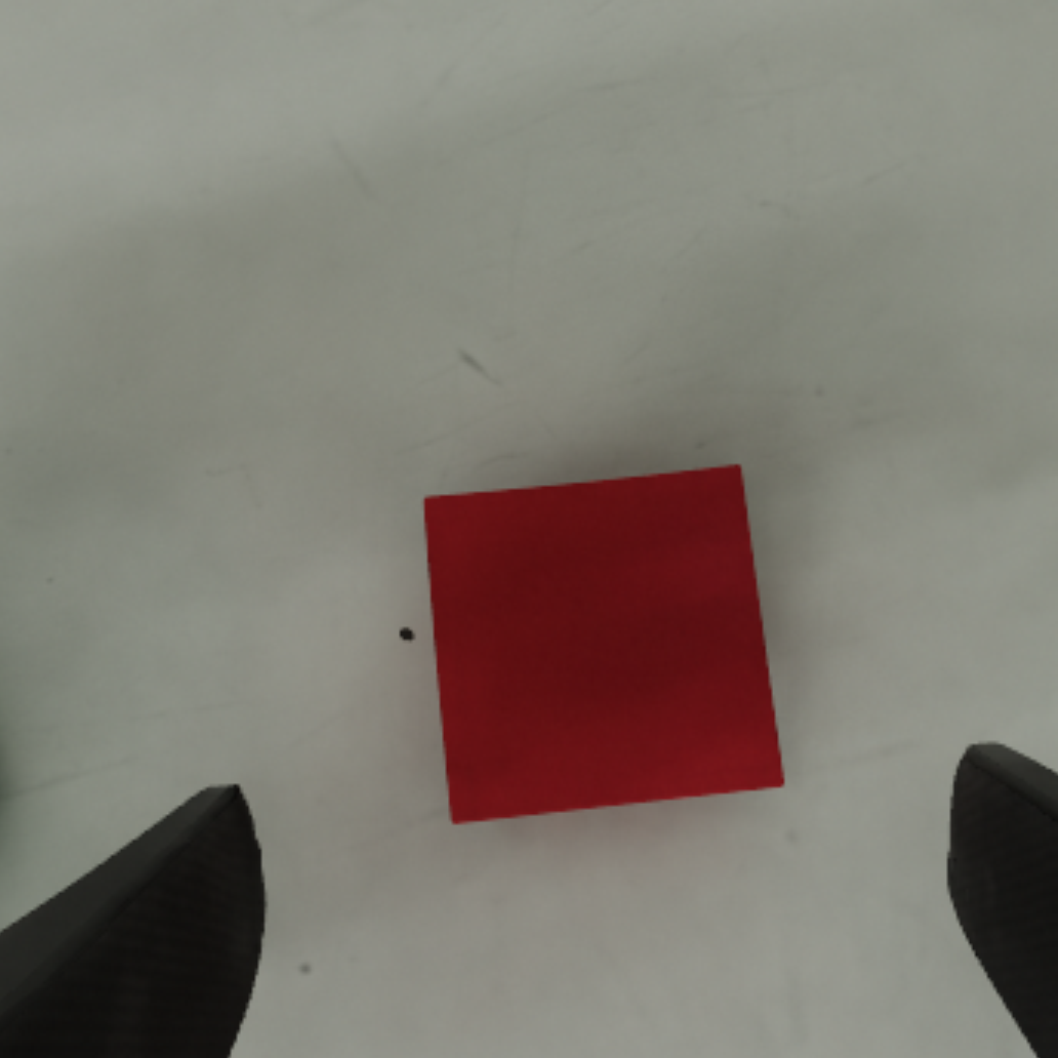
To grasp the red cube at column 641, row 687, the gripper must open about 2.0 in.
